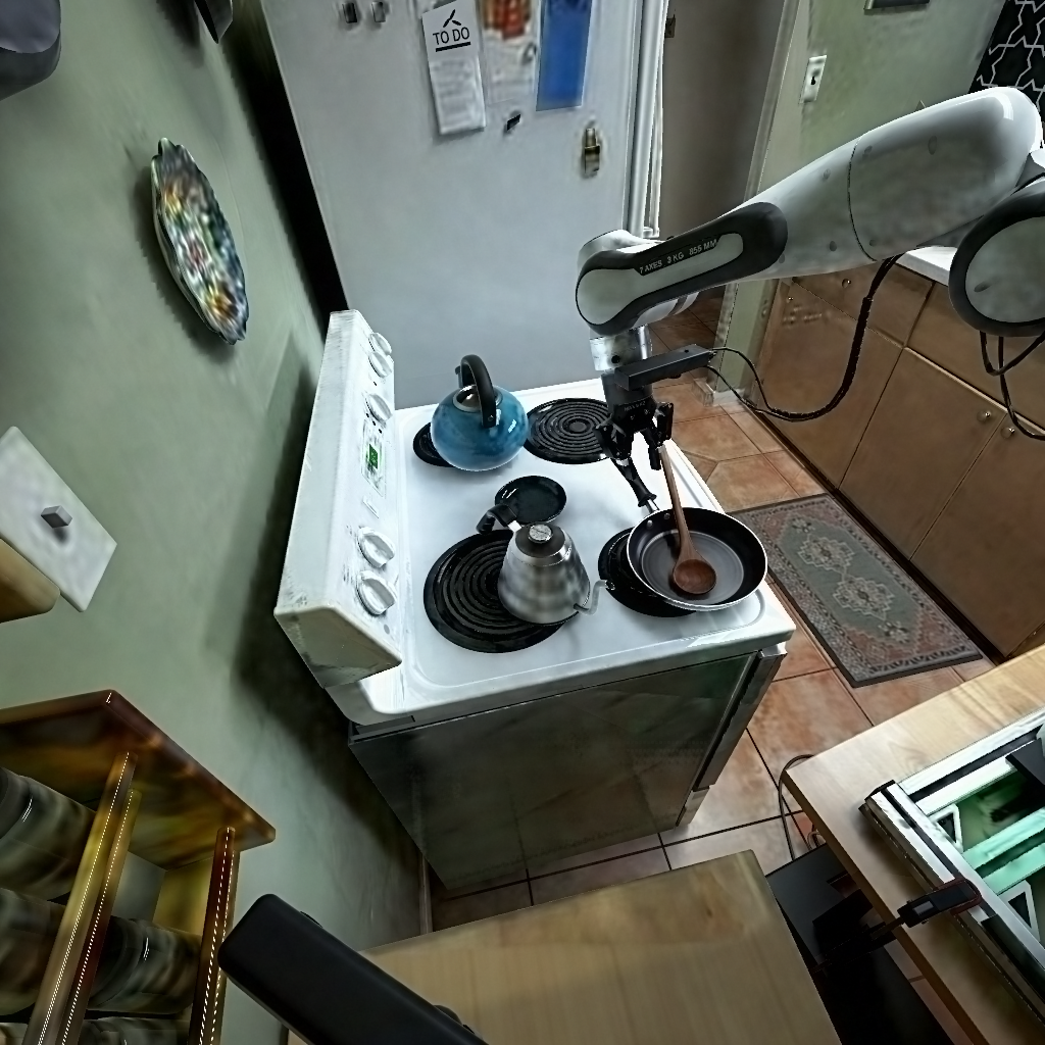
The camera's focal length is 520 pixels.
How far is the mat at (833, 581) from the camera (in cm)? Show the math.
Physical size ≈ 80.0 cm
Edges: (762, 505), (919, 673)
Size in pixels = √((919 - 762)² + (673 - 505)²) = 230 px
Depth = focal length × physical size / size in pixels = 520 × 80.0 / 230 = 180.9 cm
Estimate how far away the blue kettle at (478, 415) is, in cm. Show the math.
Physical size ≈ 18.4 cm
Edges: (437, 452), (506, 391)
Size in pixels = √((506 - 437)² + (452 - 391)²) = 92 px
Depth = focal length × physical size / size in pixels = 520 × 18.4 / 92 = 104.0 cm
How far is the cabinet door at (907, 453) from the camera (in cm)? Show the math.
Physical size ≈ 60.6 cm
Edges: (866, 518), (957, 378)
Size in pixels = √((957 - 866)² + (518 - 378)²) = 167 px
Depth = focal length × physical size / size in pixels = 520 × 60.6 / 167 = 188.7 cm
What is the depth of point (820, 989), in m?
1.125
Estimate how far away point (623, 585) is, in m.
0.846
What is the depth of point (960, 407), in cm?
158.0
